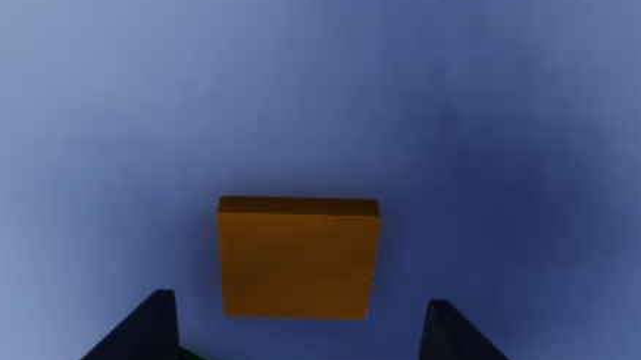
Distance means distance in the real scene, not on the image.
[request] Distance from the spot at x=435, y=326 to the spot at x=350, y=269?
[reply] 17 mm
[request] Tell me the distance from the viewpoint to the spot at x=350, y=269.
[reply] 111 mm
[request] distance the spot at x=271, y=276 and the spot at x=300, y=259
[reply] 7 mm
[request] Range to the spot at x=435, y=326?
[reply] 101 mm
[request] How far is the spot at x=300, y=259 from where the picture was taken?
[reply] 109 mm
